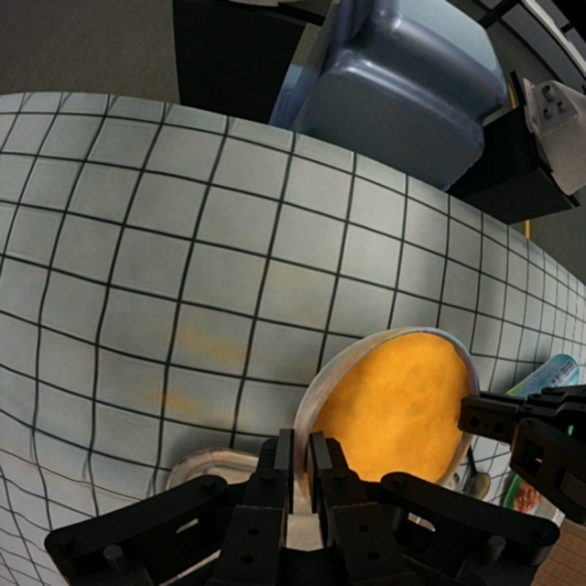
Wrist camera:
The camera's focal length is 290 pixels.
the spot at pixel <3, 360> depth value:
13 centimeters
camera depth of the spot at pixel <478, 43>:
23 centimeters
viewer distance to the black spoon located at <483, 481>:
22 centimeters
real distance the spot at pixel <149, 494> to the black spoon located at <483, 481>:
32 centimeters
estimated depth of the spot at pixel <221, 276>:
17 centimeters
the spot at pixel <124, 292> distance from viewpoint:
15 centimeters
